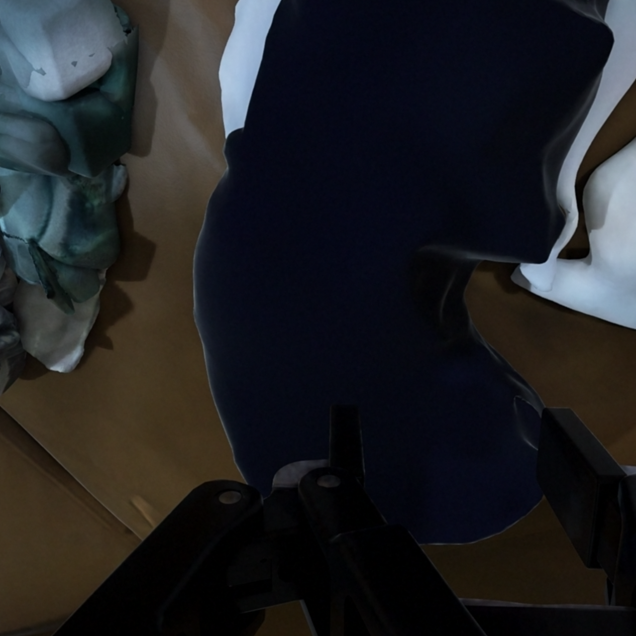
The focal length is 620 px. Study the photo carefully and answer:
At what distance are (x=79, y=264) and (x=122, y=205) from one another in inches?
1.71

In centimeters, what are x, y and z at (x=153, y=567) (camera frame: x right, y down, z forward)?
(-2.5, 3.8, 9.4)

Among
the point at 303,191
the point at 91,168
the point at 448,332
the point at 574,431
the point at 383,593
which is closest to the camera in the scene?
the point at 383,593

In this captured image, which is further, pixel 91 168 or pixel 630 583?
pixel 91 168

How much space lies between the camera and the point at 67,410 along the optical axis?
1.697 feet

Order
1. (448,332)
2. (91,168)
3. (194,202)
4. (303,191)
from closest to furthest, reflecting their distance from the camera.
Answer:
(303,191), (448,332), (91,168), (194,202)

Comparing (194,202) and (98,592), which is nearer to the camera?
(98,592)

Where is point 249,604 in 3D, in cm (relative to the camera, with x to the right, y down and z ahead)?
(-1.3, 5.3, 11.3)

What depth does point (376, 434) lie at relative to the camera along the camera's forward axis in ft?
1.135

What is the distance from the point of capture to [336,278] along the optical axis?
0.284m

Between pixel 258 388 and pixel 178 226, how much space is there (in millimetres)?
110

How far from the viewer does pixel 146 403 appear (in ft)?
1.560

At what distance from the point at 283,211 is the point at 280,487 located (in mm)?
168

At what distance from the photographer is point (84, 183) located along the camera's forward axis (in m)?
0.352

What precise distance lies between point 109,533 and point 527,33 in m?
0.598

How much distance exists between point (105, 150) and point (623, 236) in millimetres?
264

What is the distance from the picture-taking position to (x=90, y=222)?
1.191ft

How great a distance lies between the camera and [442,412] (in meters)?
0.334

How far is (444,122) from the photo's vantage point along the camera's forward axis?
0.226 metres

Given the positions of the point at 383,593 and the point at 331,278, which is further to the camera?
the point at 331,278

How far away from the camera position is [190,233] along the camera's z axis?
1.222 feet

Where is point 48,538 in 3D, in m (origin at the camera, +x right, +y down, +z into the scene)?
(-0.278, 0.228, 0.640)

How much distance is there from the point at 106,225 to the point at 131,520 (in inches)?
13.65
